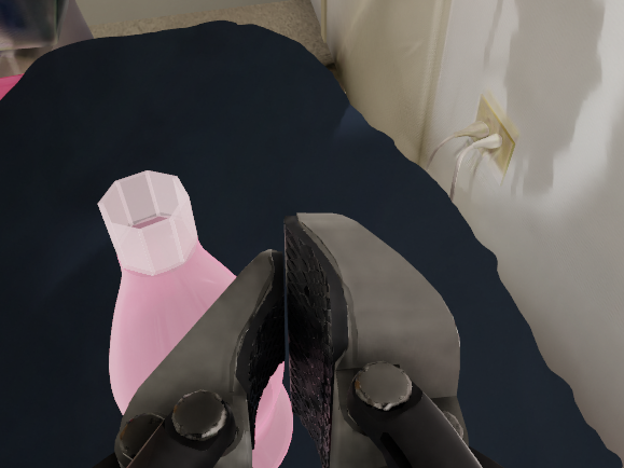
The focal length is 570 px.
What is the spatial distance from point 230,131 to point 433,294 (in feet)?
1.17

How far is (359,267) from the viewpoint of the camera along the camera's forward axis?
0.297 ft

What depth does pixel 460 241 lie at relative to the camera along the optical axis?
0.35 metres

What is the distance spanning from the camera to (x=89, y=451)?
0.852ft

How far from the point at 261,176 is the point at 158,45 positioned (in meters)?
0.21

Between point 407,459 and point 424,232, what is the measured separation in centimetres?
29.0

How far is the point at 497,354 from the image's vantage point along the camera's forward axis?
11.70 inches

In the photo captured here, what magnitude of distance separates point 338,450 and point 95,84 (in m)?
0.45

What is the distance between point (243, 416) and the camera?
8.8cm

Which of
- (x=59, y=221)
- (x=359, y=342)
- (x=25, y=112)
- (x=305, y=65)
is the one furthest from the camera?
(x=305, y=65)

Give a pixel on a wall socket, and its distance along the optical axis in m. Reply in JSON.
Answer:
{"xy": [499, 146], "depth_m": 0.781}

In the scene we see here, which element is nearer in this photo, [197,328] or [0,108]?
[197,328]

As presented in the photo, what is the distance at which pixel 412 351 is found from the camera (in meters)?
0.09

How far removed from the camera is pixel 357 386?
0.08 meters

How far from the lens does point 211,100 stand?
453 millimetres

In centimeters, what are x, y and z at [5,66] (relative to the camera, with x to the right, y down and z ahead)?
(-36.7, -20.1, 66.6)

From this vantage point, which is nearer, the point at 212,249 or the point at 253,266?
the point at 253,266

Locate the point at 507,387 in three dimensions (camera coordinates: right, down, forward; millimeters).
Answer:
(95, 75, 284)
